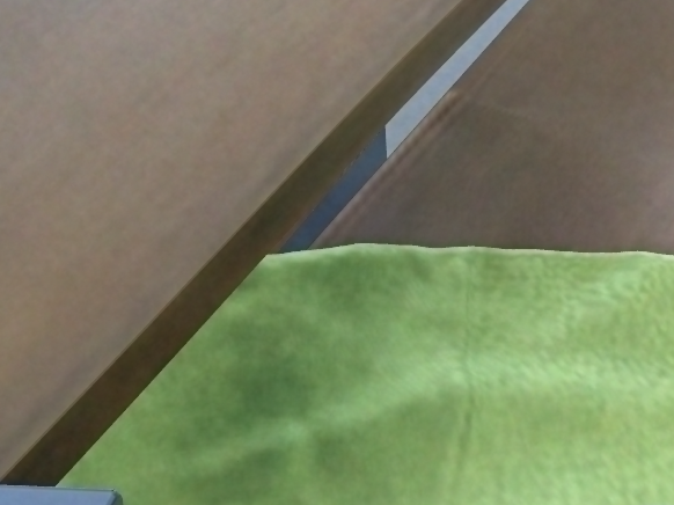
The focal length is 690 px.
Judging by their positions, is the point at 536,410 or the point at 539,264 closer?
the point at 536,410

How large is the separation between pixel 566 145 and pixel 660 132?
42mm

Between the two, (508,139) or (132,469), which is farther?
(508,139)

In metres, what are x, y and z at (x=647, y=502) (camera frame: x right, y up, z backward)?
(0.098, -0.078, -0.218)

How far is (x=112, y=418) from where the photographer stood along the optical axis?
12.9 cm

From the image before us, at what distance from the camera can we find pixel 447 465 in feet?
0.745

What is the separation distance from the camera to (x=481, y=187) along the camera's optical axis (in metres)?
0.293

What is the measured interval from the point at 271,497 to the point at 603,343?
128 mm

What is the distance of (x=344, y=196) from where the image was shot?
0.509 meters

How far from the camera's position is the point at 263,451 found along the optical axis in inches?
9.25

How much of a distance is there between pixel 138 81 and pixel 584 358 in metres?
0.177

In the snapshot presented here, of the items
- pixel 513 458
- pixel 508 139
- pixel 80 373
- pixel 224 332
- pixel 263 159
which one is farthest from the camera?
pixel 508 139

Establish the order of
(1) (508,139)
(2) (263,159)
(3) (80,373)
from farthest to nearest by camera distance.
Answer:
(1) (508,139) → (2) (263,159) → (3) (80,373)

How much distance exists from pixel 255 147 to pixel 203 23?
4.5 cm

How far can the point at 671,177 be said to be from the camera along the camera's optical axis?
28.6cm

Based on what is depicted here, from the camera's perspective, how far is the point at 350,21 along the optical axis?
6.48 inches

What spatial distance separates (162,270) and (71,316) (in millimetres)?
18

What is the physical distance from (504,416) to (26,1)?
192mm

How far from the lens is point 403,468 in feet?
0.750

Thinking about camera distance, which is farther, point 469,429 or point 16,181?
point 469,429

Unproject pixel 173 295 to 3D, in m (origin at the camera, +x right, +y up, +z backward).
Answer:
(-0.030, -0.008, -0.127)

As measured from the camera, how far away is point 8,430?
116 mm

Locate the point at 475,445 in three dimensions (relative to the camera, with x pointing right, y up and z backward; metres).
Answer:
(0.046, -0.064, -0.229)
